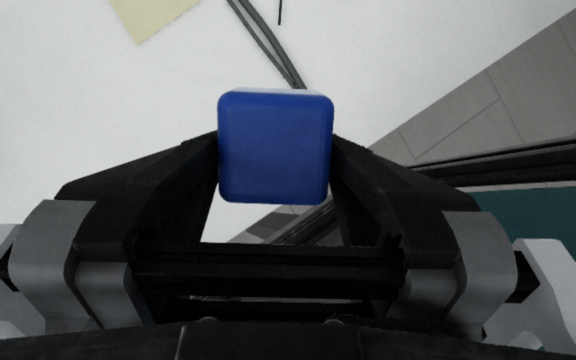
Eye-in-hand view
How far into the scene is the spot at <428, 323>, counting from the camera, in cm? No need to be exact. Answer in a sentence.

From the viewpoint of this photo, the spot at <428, 323> is 8 cm away.

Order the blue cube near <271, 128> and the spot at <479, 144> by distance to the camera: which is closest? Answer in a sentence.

Between the blue cube near <271, 128> and the spot at <479, 144>, the lens is nearest to the blue cube near <271, 128>.

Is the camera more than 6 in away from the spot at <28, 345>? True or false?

False

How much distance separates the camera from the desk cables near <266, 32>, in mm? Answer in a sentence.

Looking through the camera, the desk cables near <266, 32> is about 378 mm away.

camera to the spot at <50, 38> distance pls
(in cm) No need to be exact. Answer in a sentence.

Seen from the camera, the spot at <50, 38> lies at a depth of 32 cm.

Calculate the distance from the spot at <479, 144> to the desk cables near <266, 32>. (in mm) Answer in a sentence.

A string stretched from the spot at <479, 144> to the desk cables near <266, 32> would measure 1267 mm.

